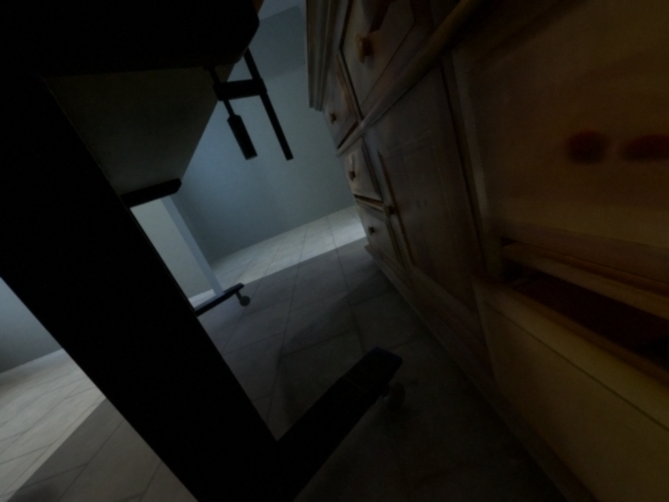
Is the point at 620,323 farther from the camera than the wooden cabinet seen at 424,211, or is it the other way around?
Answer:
The wooden cabinet seen at 424,211
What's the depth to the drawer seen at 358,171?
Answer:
~84.2 cm
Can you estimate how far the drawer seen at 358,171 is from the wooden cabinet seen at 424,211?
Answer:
~43.4 cm
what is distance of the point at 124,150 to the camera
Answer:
~61.5 cm
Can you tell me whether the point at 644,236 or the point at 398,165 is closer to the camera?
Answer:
The point at 644,236
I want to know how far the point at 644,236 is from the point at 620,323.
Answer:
~25.8 cm
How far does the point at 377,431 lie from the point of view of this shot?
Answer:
~51.0 cm
